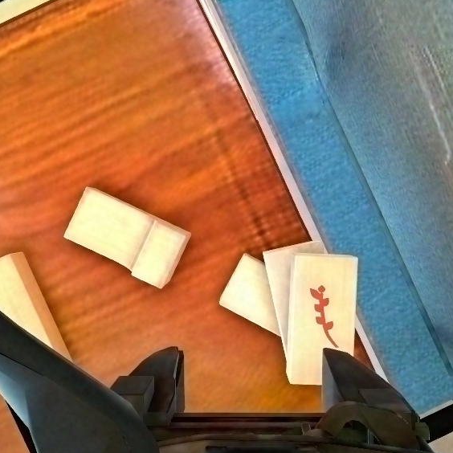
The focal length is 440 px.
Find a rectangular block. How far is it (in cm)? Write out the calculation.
Location: (326, 297)
Edges: (319, 384), (324, 253)
Apparent span = √((324 − 319)² + (384 − 253)²) = 131 px
Actual span ≈ 6.1 cm
Distance from the camera = focal length × actual span / apparent span = 440 × 6.1 / 131 = 20.5 cm
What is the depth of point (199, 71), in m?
0.244
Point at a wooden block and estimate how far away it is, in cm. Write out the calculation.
Location: (144, 238)
Edges: (115, 260), (139, 208)
Apparent span = √((139 − 115)² + (260 − 208)²) = 57 px
Actual span ≈ 3.0 cm
Distance from the camera = focal length × actual span / apparent span = 440 × 3.0 / 57 = 23.2 cm
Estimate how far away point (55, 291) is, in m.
0.247
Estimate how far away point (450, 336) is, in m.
0.476
